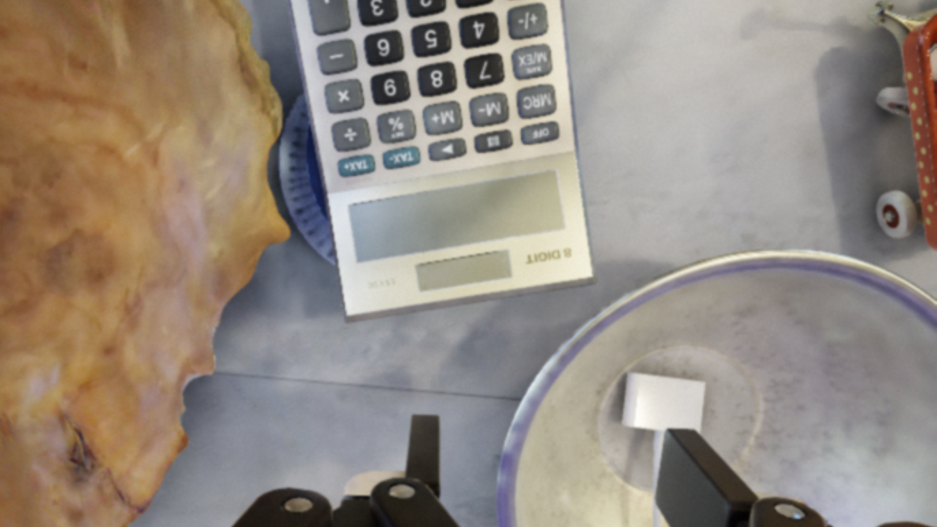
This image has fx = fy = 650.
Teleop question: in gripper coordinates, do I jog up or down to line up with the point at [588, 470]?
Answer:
down
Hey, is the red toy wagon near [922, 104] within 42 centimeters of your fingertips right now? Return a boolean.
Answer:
True
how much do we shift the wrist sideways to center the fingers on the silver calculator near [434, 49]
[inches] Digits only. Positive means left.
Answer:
+1.2
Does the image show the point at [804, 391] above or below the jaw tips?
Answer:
Above
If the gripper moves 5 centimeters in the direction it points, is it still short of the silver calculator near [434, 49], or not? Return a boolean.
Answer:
True
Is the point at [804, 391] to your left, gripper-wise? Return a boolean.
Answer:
False
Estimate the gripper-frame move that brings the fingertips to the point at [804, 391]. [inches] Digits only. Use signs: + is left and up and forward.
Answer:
[-5.9, -1.5, +5.8]
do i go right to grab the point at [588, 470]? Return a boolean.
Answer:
True
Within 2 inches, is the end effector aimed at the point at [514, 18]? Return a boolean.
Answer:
False
